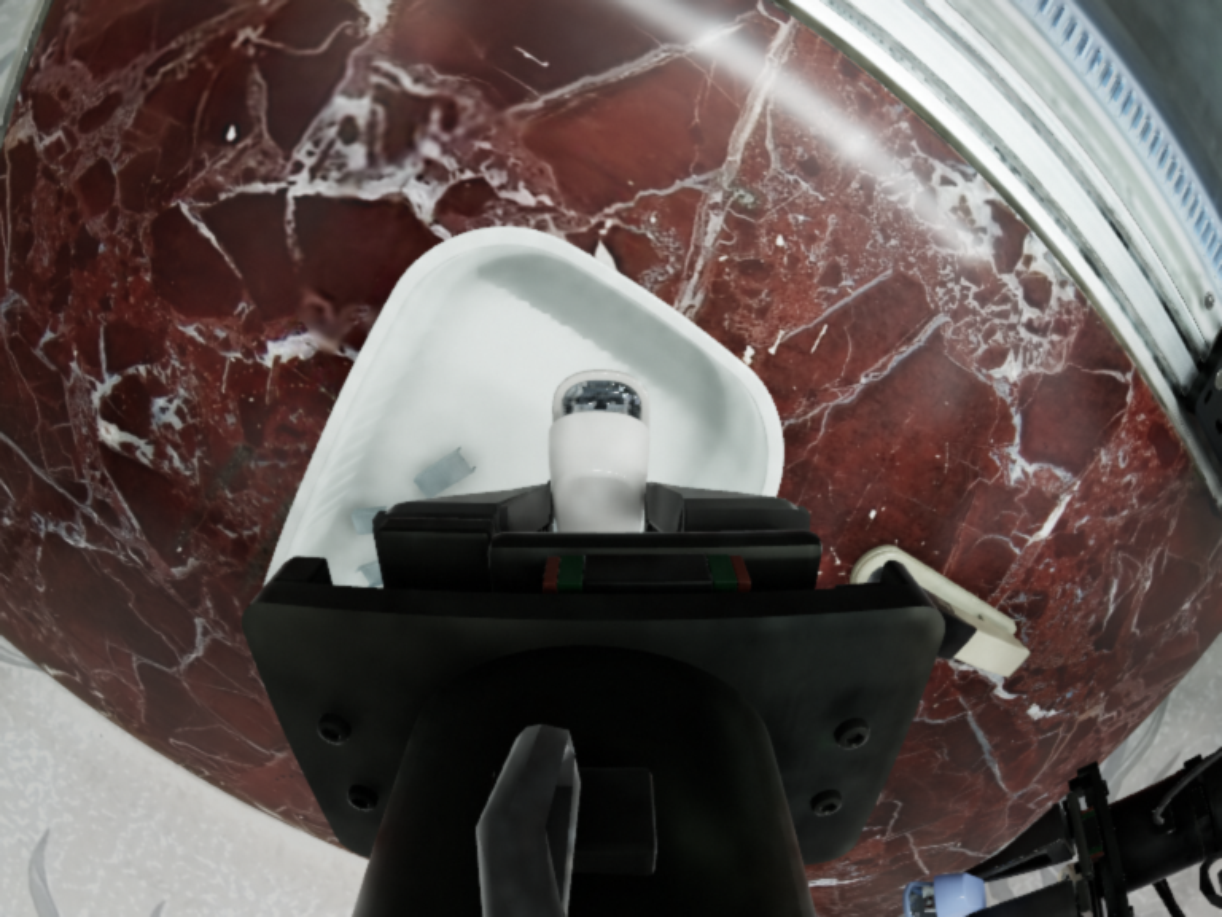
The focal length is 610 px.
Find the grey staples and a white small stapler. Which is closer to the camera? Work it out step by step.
Grey staples: pixel (443, 473), depth ≈ 28.5 cm
White small stapler: pixel (586, 481), depth ≈ 14.3 cm
Depths: 14.3 < 28.5
Closer: white small stapler
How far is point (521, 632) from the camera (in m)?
0.074
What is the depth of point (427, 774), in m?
0.061
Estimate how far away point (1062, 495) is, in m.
0.310
